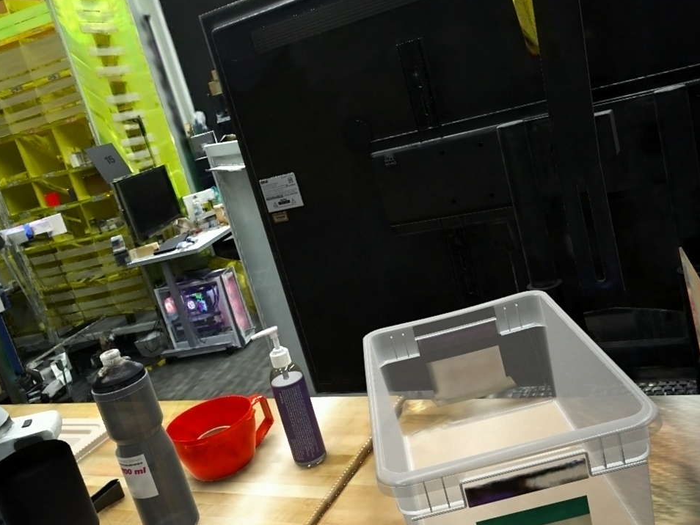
Question: If I drew a straight line from the spot at pixel (34, 458) to the purple pump bottle at (286, 397), how long would it be in meters?
Answer: 0.794 meters

Question: If I drew a straight line from the clear plastic box at (533, 432) to the grey bottle at (146, 472), how long would it be in meters?
Answer: 0.513 meters

Question: If I drew a straight line from the spot at pixel (231, 434) to the red cup at (184, 435), how long would it be in meters?
Answer: 0.130 meters

Question: If I drew a straight line from the spot at pixel (199, 498) to the spot at pixel (108, 442), how long would it be in meters?
Answer: 0.359 meters

